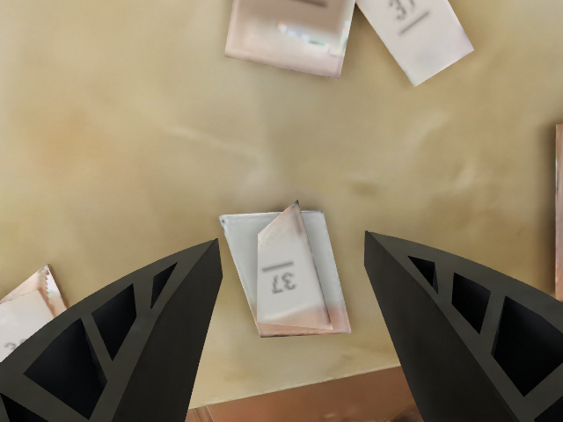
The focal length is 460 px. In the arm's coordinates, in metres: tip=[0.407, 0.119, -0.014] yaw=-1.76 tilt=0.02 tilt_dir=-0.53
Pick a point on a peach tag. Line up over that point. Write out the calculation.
Peach tag: pixel (41, 280)
Going straight down, the gripper lands at: (286, 216)
Error right in the image ≈ -0.087 m
Error up in the image ≈ -0.020 m
Image right, in the arm's axes = (cos(yaw), sin(yaw)) = (cos(-1.76), sin(-1.76)) = (-0.188, -0.982)
Image up, in the arm's axes = (-sin(yaw), cos(yaw)) = (0.982, -0.188)
Move = error right × image right + error up × image up = -0.087 × (-0.188, -0.982) + (-0.020) × (0.982, -0.188) = (-0.003, 0.089) m
New position = tip + move = (0.407, 0.119) + (-0.003, 0.089) = (0.404, 0.208) m
Length of the move = √((-0.003)² + 0.089²) = 0.089 m
Already lined up (within 0.02 m)? 0.089 ≥ 0.02, so no
